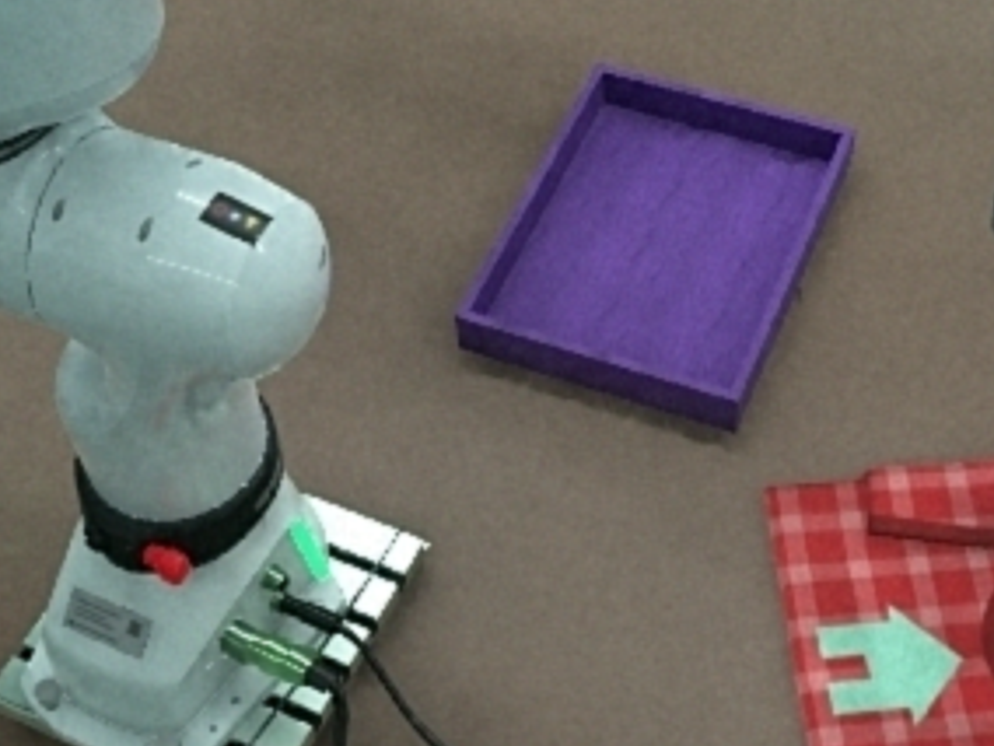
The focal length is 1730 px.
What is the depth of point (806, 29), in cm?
148.2
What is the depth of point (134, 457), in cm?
96.0
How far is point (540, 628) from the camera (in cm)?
115.8
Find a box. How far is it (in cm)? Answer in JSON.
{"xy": [635, 264], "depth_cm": 133.2}
